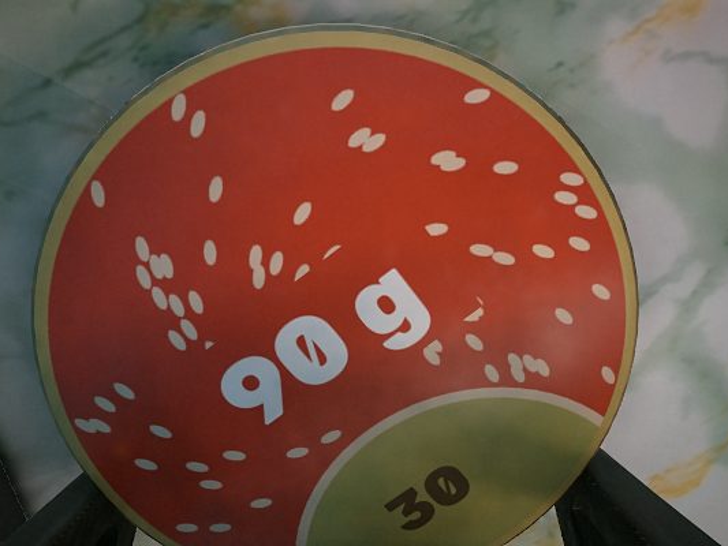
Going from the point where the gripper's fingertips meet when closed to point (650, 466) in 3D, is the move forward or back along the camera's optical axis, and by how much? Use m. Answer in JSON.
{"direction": "forward", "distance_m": 0.022}

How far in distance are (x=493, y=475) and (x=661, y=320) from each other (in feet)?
0.21

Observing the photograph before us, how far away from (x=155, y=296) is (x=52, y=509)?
0.04m

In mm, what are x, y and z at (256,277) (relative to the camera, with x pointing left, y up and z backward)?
(16, -1, -68)

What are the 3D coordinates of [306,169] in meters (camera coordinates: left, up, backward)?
(0.008, 0.015, -0.065)

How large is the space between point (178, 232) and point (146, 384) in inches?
0.99

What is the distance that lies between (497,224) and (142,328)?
56 mm

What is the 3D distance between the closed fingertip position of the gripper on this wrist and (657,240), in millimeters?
86

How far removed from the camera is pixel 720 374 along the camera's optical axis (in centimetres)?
11.4

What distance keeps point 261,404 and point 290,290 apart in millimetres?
20

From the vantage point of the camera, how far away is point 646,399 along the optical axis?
0.377ft

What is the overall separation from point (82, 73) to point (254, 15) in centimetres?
3.7

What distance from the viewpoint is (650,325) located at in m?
0.11

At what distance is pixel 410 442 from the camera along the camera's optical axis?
76 millimetres

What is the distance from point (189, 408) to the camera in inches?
2.87

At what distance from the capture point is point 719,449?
0.12 metres

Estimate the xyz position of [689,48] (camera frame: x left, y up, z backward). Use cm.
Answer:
(-6.9, 4.8, -9.5)

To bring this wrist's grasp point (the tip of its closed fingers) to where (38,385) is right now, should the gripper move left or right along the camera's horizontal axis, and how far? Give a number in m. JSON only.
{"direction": "left", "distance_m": 0.073}

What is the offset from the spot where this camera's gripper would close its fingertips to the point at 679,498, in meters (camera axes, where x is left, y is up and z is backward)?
(-0.090, -0.023, -0.025)

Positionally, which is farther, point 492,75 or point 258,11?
point 258,11

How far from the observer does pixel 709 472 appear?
121mm

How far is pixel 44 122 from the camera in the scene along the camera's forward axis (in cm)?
9.4

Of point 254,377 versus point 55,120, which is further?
point 55,120

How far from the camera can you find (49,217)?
0.07m

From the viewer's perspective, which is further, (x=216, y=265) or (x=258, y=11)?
(x=258, y=11)
